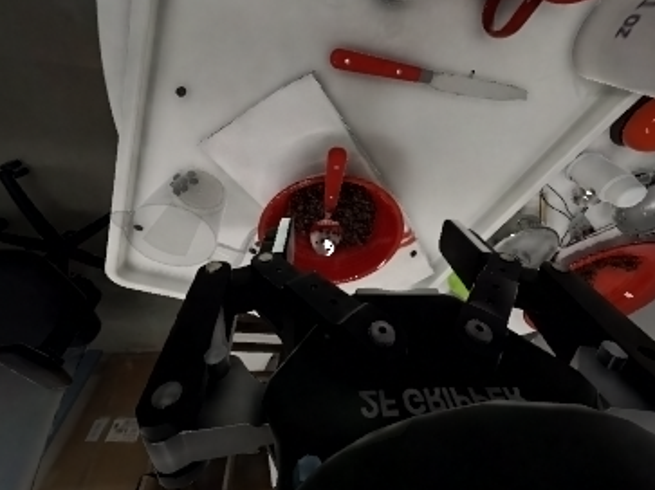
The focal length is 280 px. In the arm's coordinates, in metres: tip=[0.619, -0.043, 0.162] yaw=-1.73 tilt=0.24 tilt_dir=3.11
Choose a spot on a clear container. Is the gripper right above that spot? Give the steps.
Clear container: at (166, 220)
Spot straight below the gripper: (342, 129)
Gap right in the picture ≈ -0.195 m
Gap up in the picture ≈ -0.101 m
Picture right, in the arm's axes = (cos(yaw), sin(yaw)) = (cos(-1.73), sin(-1.73)) = (-0.159, -0.987)
Picture up, in the arm's axes = (-sin(yaw), cos(yaw)) = (0.987, -0.159)
Move = gap right · picture right + gap up · picture up = -0.195 · (-0.159, -0.987) + (-0.101) · (0.987, -0.159) = (-0.069, 0.209) m
Target = tip + move = (0.619, -0.043) + (-0.069, 0.209) = (0.550, 0.166) m
Length of the move = √((-0.069)² + 0.209²) = 0.220 m
Lined up (within 0.02 m)? 0.220 ≥ 0.02, so no
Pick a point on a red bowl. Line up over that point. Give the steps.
Red bowl: at (332, 269)
Spot straight below the gripper: (342, 129)
Gap right in the picture ≈ -0.004 m
Gap up in the picture ≈ -0.177 m
Picture right, in the arm's axes = (cos(yaw), sin(yaw)) = (cos(-1.73), sin(-1.73)) = (-0.159, -0.987)
Picture up, in the arm's axes = (-sin(yaw), cos(yaw)) = (0.987, -0.159)
Move = gap right · picture right + gap up · picture up = -0.004 · (-0.159, -0.987) + (-0.177) · (0.987, -0.159) = (-0.174, 0.032) m
Target = tip + move = (0.619, -0.043) + (-0.174, 0.032) = (0.445, -0.011) m
Length of the move = √((-0.174)² + 0.032²) = 0.177 m
Lined up to begin with (within 0.02 m)? 0.177 ≥ 0.02, so no
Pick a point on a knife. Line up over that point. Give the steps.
Knife: at (495, 94)
Spot straight below the gripper: (342, 129)
Gap right in the picture ≈ 0.158 m
Gap up in the picture ≈ 0.040 m
Picture right, in the arm's axes = (cos(yaw), sin(yaw)) = (cos(-1.73), sin(-1.73)) = (-0.159, -0.987)
Picture up, in the arm's axes = (-sin(yaw), cos(yaw)) = (0.987, -0.159)
Move = gap right · picture right + gap up · picture up = 0.158 · (-0.159, -0.987) + 0.040 · (0.987, -0.159) = (0.014, -0.162) m
Target = tip + move = (0.619, -0.043) + (0.014, -0.162) = (0.633, -0.205) m
Length of the move = √(0.014² + (-0.162)²) = 0.163 m
Lined up to begin with (within 0.02 m)? 0.163 ≥ 0.02, so no
